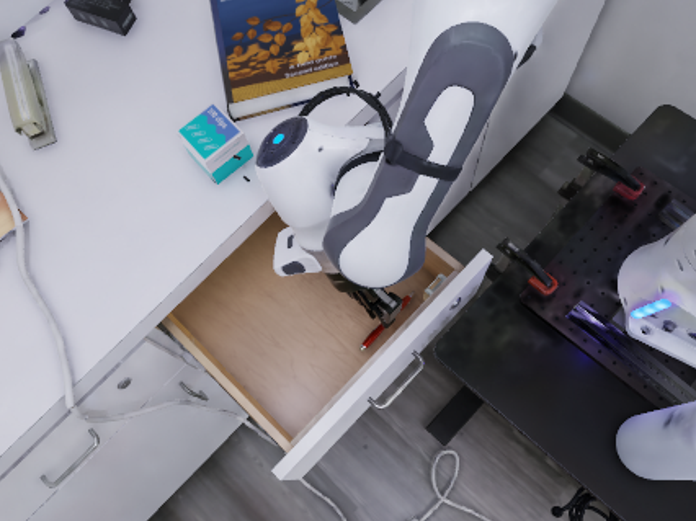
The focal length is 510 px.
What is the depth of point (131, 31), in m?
0.869
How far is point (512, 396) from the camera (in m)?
0.759
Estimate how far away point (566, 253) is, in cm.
79.7
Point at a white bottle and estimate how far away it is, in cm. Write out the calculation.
Pixel: (644, 436)
Edge pixels: (684, 403), (684, 479)
Size in pixels = 479 - 403 = 76 px
Real size ≈ 9.2 cm
Distance = focal length · real size / size in pixels = 510 · 9.2 / 76 = 61.7 cm
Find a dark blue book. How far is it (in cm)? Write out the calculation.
Pixel: (257, 22)
Edge pixels: (217, 51), (339, 21)
Size in pixels = √((339 - 217)² + (51 - 21)²) = 126 px
Real size ≈ 19.1 cm
Distance = focal length · real size / size in pixels = 510 · 19.1 / 126 = 77.3 cm
